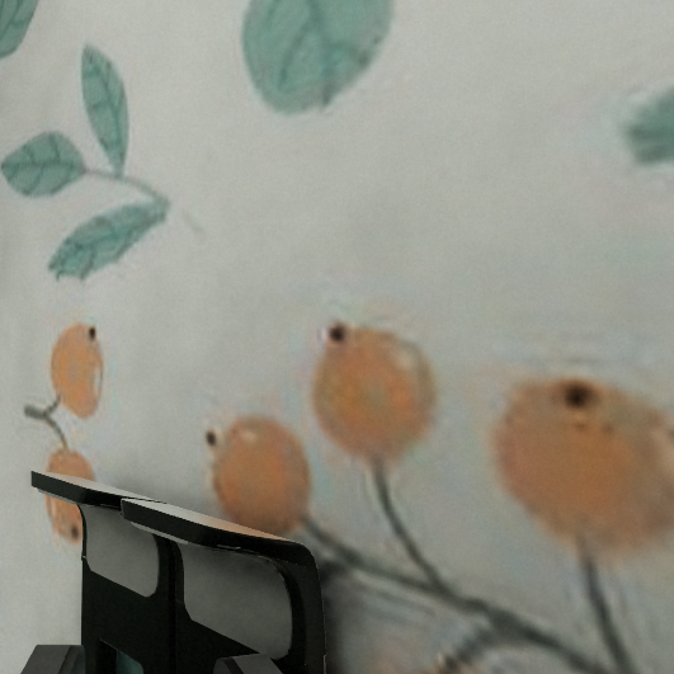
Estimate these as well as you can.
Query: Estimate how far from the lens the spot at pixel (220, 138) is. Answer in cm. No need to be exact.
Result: 12 cm
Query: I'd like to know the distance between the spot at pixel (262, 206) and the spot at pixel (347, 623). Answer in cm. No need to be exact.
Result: 7 cm
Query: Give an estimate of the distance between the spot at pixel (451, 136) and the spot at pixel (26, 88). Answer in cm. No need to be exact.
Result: 13 cm
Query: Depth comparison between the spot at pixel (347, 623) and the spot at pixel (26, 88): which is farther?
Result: the spot at pixel (26, 88)
